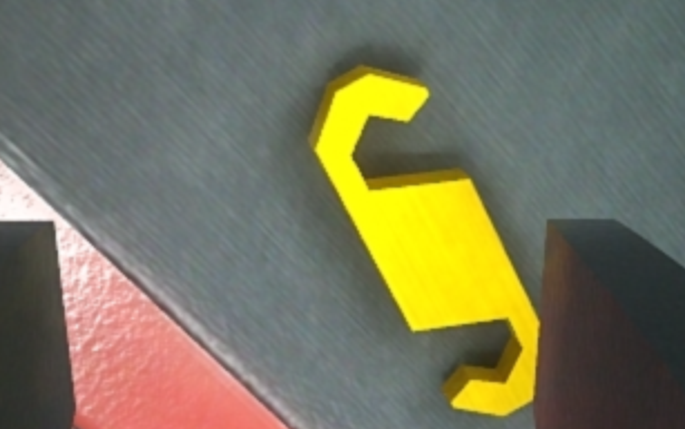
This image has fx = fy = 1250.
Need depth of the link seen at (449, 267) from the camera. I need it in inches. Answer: 9.7in
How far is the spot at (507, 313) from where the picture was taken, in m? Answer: 0.253m
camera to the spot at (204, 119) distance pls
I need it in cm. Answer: 23.6cm
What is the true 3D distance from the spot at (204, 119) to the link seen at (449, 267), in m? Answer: 0.056m
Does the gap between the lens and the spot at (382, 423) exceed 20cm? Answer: yes
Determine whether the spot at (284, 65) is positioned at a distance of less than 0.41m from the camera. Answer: yes
